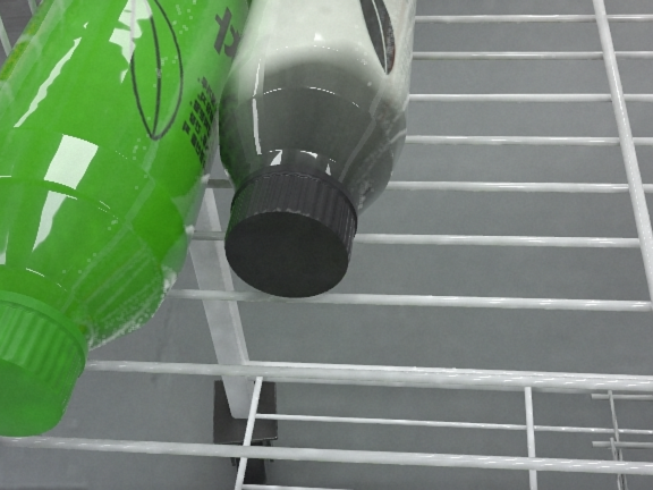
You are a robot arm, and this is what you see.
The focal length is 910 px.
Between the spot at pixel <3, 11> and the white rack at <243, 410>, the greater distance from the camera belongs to the spot at pixel <3, 11>.
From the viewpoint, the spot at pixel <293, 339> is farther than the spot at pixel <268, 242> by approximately forty-nine centimetres.
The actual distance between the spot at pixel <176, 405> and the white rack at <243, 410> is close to eleven centimetres.
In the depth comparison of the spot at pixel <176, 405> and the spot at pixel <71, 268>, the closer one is the spot at pixel <71, 268>.
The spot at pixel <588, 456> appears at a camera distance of sixty-two centimetres.
